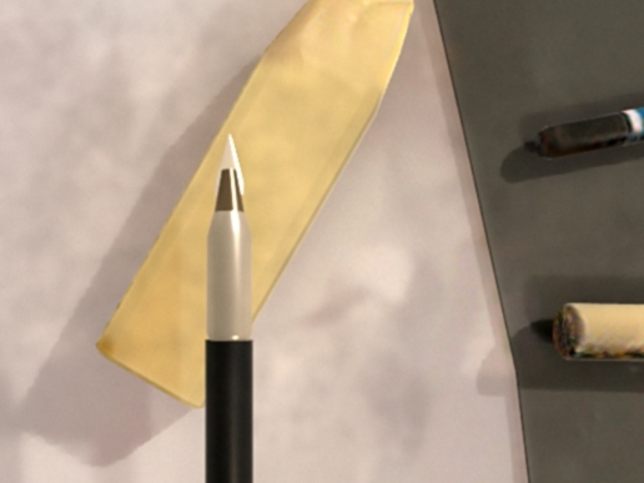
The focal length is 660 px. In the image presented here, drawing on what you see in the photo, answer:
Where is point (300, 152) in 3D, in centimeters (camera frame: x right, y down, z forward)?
(-0.5, -1.8, 13.8)

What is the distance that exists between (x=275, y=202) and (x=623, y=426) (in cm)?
9.8

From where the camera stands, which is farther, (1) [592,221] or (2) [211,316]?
(1) [592,221]

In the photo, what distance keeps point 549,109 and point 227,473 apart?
0.11 meters

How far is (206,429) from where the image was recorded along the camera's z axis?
0.10m

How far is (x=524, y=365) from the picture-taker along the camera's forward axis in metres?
0.16

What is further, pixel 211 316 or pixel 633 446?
pixel 633 446

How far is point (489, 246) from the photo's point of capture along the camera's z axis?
0.527 feet

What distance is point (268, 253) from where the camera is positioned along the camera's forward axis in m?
0.14

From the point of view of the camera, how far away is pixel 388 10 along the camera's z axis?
149 mm

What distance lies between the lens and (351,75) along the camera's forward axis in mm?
141

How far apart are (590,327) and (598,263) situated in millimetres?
21

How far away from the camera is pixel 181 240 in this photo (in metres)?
0.13

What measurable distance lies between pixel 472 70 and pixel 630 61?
37 millimetres

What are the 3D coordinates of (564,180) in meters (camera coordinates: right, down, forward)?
(0.056, -0.013, 0.164)

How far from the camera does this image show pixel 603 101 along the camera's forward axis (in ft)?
0.54
